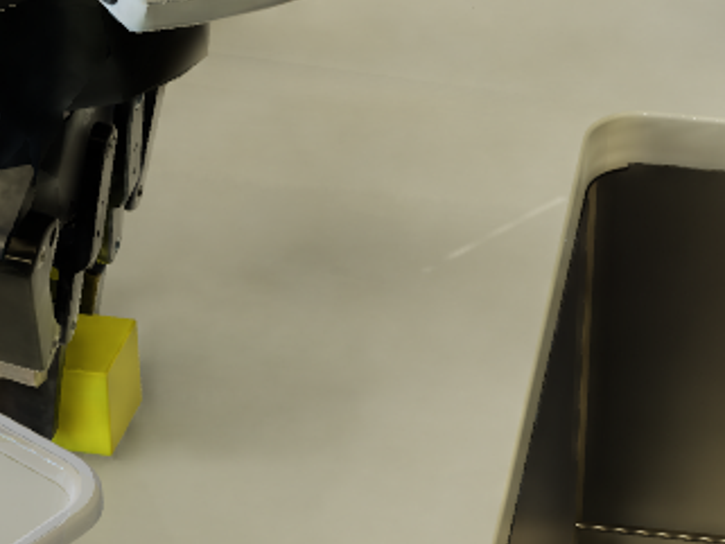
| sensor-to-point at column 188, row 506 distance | 1.48 m. |
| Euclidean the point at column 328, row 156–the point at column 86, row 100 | 0.23 m. |
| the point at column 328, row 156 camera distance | 1.63 m. |
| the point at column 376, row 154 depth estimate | 1.63 m. |
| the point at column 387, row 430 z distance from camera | 1.51 m. |
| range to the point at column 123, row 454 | 1.50 m. |
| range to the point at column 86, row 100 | 1.40 m. |
